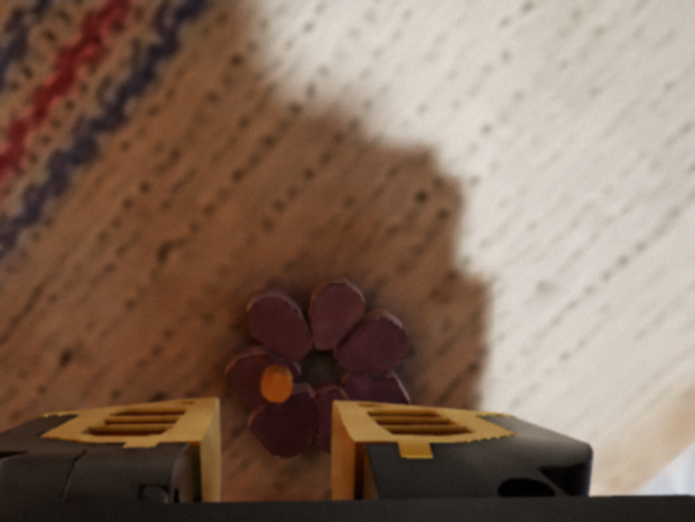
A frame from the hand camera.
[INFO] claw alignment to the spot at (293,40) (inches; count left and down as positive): [0, -3]
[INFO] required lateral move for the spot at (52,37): left
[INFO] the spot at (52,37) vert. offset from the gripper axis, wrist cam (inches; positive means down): -3
